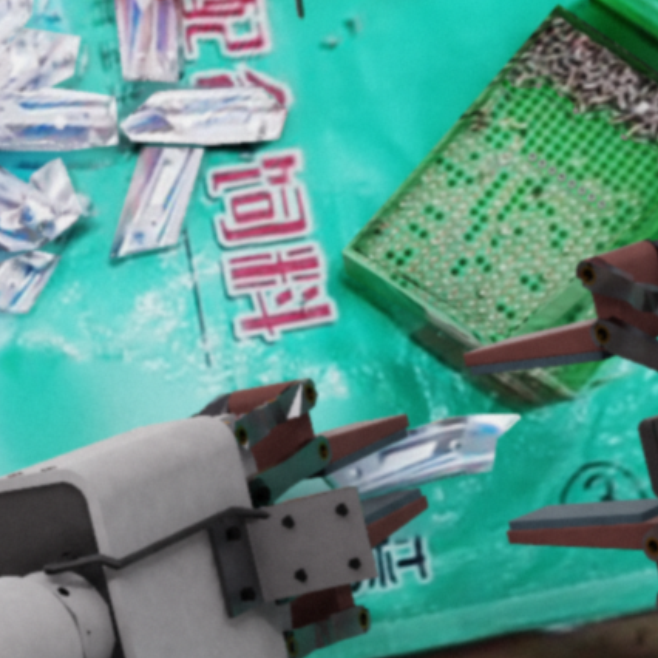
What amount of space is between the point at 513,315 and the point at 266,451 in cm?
20.0

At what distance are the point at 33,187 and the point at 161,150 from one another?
2.02 inches

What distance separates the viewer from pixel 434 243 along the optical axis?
115.7 cm

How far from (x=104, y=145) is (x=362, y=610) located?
291 millimetres

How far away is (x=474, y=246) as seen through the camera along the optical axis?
115.6 cm

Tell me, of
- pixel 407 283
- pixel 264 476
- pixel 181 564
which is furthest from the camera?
pixel 407 283

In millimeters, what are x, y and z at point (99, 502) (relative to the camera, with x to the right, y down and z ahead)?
(-62, 47, 845)

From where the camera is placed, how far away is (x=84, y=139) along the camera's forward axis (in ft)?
3.925

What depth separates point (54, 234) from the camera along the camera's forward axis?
3.865ft

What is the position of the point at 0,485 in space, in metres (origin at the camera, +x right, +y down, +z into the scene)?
(-0.090, 0.043, 0.859)

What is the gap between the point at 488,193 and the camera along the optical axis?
1163 mm

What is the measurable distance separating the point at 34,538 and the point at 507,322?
328 millimetres

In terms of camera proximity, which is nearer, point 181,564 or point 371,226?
point 181,564

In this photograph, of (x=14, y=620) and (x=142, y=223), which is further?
(x=142, y=223)

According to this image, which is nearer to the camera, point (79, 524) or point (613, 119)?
point (79, 524)

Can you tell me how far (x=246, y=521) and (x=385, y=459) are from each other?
0.447ft

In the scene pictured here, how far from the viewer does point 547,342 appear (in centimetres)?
97.4

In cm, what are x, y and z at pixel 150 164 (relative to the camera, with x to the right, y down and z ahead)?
(-6.8, -6.3, 119.1)

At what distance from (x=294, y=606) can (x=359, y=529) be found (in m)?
0.083

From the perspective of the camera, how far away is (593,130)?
1.168 m

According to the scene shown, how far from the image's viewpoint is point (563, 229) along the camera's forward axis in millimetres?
1156

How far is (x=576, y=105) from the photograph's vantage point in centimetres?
116.7

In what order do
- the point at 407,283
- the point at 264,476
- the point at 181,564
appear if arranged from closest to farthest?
1. the point at 181,564
2. the point at 264,476
3. the point at 407,283
